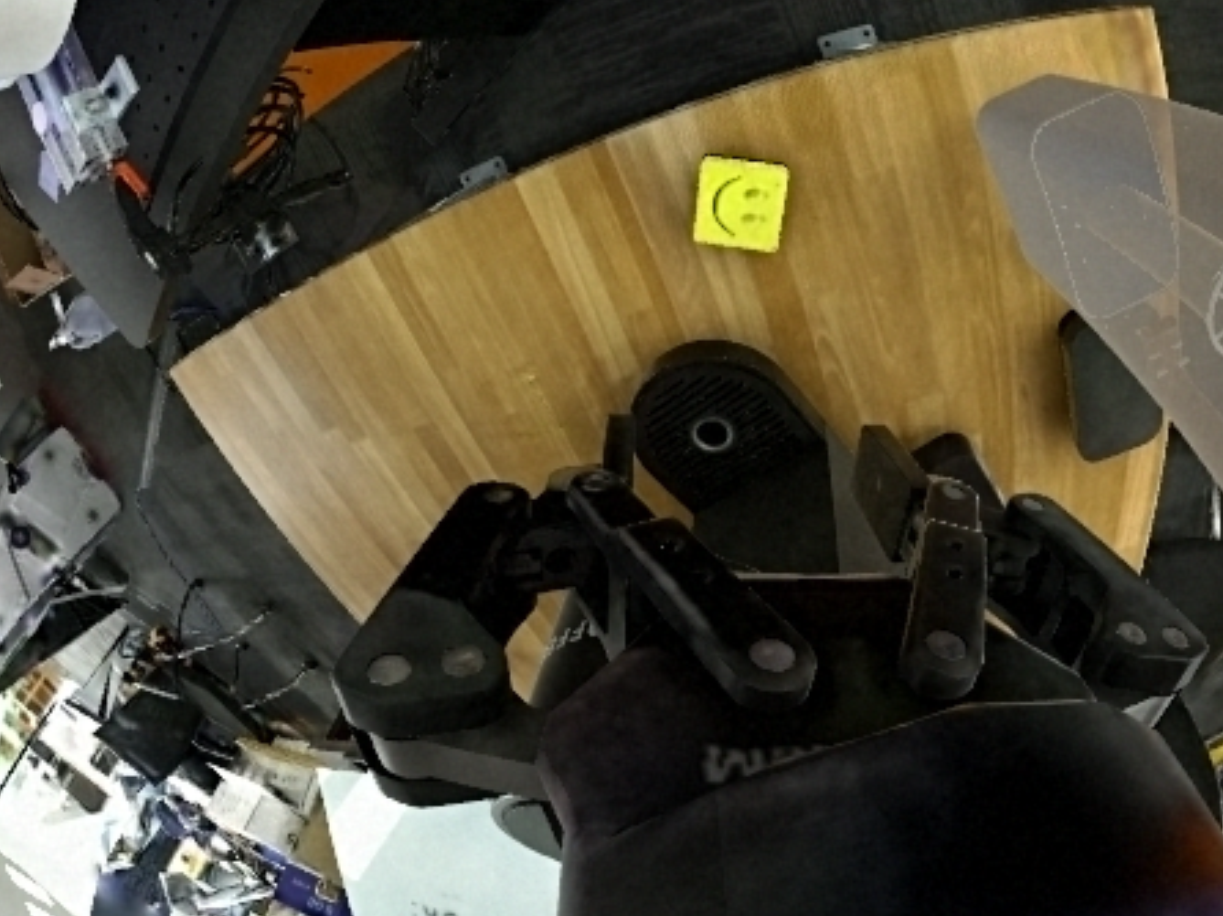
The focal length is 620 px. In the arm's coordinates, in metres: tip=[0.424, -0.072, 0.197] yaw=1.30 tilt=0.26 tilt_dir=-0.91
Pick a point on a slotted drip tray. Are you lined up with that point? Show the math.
Slotted drip tray: at (804, 434)
Spot straight below the gripper: (753, 228)
Error right in the picture ≈ 0.051 m
Error up in the picture ≈ -0.134 m
Picture right, in the arm's axes = (cos(yaw), sin(yaw)) = (cos(1.30), sin(1.30)) = (0.267, 0.964)
Picture up, in the arm's axes = (-sin(yaw), cos(yaw)) = (-0.964, 0.267)
Move = error right × picture right + error up × picture up = 0.051 × (0.267, 0.964) + (-0.134) × (-0.964, 0.267) = (0.143, 0.013) m
Goal = tip + move = (0.424, -0.072) + (0.143, 0.013) = (0.567, -0.059) m
Distance to move = √(0.143² + 0.013²) = 0.144 m
Lined up (within 0.02 m)? 0.144 ≥ 0.02, so no
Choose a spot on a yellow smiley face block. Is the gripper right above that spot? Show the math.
Yellow smiley face block: at (736, 196)
Spot straight below the gripper: (753, 228)
Error right in the picture ≈ -0.012 m
Error up in the picture ≈ 0.018 m
Picture right, in the arm's axes = (cos(yaw), sin(yaw)) = (cos(1.30), sin(1.30)) = (0.267, 0.964)
Picture up, in the arm's axes = (-sin(yaw), cos(yaw)) = (-0.964, 0.267)
Move = error right × picture right + error up × picture up = -0.012 × (0.267, 0.964) + 0.018 × (-0.964, 0.267) = (-0.021, -0.007) m
Goal = tip + move = (0.424, -0.072) + (-0.021, -0.007) = (0.403, -0.079) m
Distance to move = √((-0.021)² + (-0.007)²) = 0.022 m
Lined up (within 0.02 m)? 0.022 ≥ 0.02, so no
